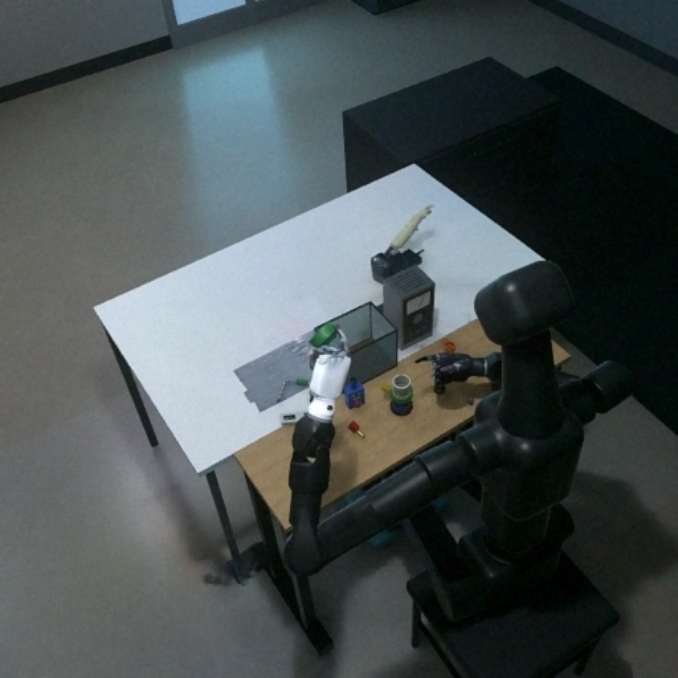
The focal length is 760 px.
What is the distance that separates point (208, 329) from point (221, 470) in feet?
2.483

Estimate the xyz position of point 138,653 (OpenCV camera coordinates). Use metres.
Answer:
(-0.656, 1.029, 2.475)

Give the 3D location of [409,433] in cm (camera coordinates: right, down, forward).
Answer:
(19.6, 26.2, 209.3)

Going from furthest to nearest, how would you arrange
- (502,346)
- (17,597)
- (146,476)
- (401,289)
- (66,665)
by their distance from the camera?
(146,476)
(17,597)
(66,665)
(401,289)
(502,346)

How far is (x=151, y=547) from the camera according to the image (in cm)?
273.0

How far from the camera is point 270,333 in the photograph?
238.2 cm

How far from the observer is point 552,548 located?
76.25 inches

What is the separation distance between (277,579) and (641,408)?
1.584m

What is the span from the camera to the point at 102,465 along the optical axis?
2983 millimetres

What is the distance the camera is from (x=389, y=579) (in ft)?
8.526

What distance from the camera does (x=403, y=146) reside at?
3.134 metres

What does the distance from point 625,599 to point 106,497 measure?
74.46 inches

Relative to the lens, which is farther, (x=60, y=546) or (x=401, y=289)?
(x=60, y=546)

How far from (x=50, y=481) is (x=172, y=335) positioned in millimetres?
986

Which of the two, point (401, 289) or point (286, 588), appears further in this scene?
point (286, 588)

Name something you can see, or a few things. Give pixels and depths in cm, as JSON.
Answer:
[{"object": "power supply", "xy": [408, 291], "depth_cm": 215.1}, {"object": "air pump", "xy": [352, 397], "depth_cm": 213.0}]

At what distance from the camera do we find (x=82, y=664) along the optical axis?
2.462m

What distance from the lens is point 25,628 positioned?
2.554 m
